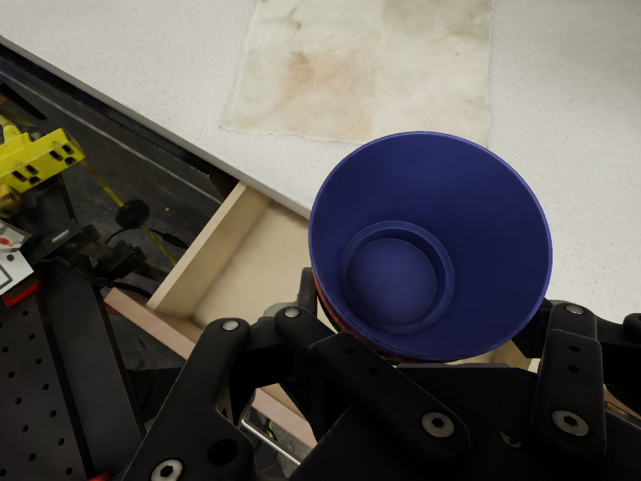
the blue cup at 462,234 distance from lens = 16 cm
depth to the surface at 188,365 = 9 cm
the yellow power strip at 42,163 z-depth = 38 cm
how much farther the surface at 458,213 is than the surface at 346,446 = 8 cm
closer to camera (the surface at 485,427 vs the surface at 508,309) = The surface at 485,427
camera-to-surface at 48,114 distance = 78 cm
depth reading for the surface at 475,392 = 9 cm
